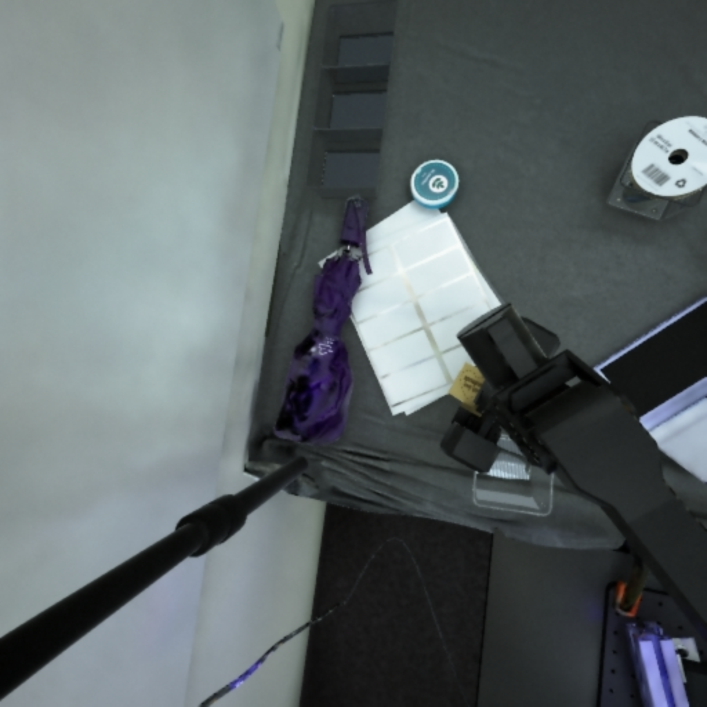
is the clear case seen at <539, 504> more distant from the lens than the clear tray seen at <350, 83>
Return a boolean.
=> False
Determine whether the point at <202, 682> is positioned farther from the camera than the ribbon spool seen at <657, 141>. Return a boolean.
=> True
Between the purple umbrella seen at <318, 414> and the point at <673, 540>, what's closest to the camera?
=> The point at <673, 540>
how about the point at <290, 416>, is it farther than 0.9 m from the camera
Return a boolean.
=> False
For my depth test, please say which of the point at <379, 532> and the point at <637, 384> is the farther object.
=> The point at <379, 532>
Q: distance between the clear case seen at <539, 504> and the purple umbrella seen at <318, 414>?
=> 0.333 m
